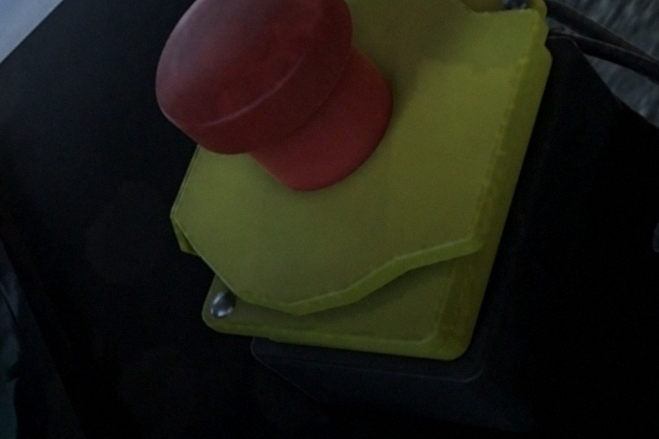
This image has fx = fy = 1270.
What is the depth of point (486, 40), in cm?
24.2
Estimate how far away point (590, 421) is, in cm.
24.8
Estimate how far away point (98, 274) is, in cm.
36.3
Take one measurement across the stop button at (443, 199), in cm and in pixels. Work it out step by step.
Physical span ≈ 8.7 cm
Endpoints: (191, 162), (594, 221)
Apparent span = √((594 − 191)² + (221 − 162)²) = 407 px
